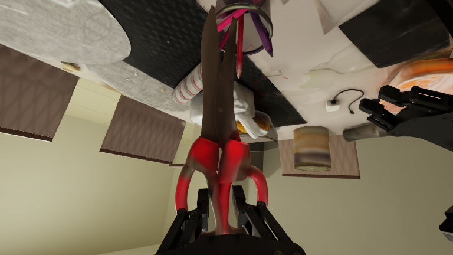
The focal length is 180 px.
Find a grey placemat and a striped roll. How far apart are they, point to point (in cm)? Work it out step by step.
Grey placemat: pixel (148, 86), depth ≈ 64.4 cm
Striped roll: pixel (186, 89), depth ≈ 52.8 cm
Difference across the image ≈ 16.4 cm
Depth difference = 64.4 - 52.8 = 11.6 cm
Straight-line distance = √(difference across the image² + depth difference²) = √(16.4² + 11.6²) = 20.1 cm
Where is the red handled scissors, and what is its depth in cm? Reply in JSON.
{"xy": [220, 92], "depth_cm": 15.1}
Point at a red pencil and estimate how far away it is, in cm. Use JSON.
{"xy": [240, 19], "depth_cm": 30.4}
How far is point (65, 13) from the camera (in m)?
0.373
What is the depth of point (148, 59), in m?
0.499
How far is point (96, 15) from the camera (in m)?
0.372
